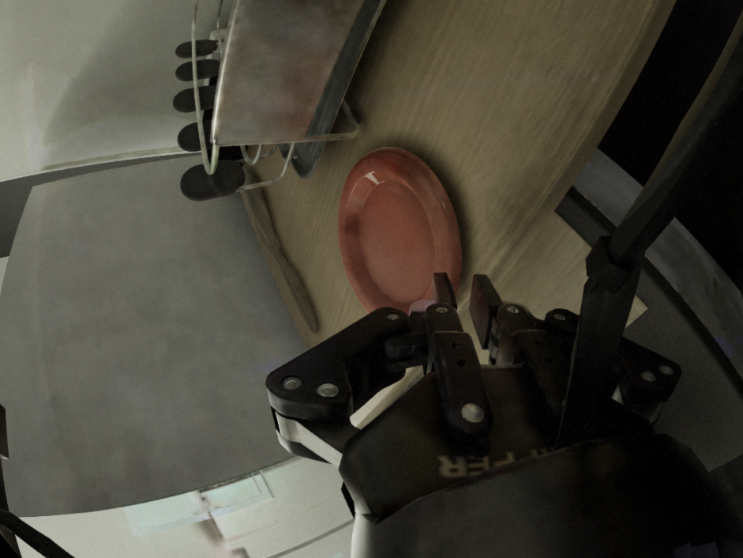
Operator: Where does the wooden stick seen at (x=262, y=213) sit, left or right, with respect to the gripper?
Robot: left
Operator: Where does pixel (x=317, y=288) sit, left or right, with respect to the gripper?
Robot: left
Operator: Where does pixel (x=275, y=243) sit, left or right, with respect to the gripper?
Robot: left
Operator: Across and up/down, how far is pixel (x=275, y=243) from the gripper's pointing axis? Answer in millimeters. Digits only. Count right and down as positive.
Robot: (-209, 66)
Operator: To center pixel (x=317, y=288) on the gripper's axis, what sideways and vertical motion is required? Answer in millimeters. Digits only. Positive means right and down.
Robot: (-123, 90)
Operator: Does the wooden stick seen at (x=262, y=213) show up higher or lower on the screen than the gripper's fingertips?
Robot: higher
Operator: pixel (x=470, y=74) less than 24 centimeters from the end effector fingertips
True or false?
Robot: true
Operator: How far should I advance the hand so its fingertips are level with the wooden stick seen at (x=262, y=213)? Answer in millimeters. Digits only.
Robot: 321
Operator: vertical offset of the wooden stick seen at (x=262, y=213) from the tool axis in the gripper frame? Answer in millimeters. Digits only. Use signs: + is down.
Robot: 30
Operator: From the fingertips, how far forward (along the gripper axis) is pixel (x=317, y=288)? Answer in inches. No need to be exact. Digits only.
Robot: 7
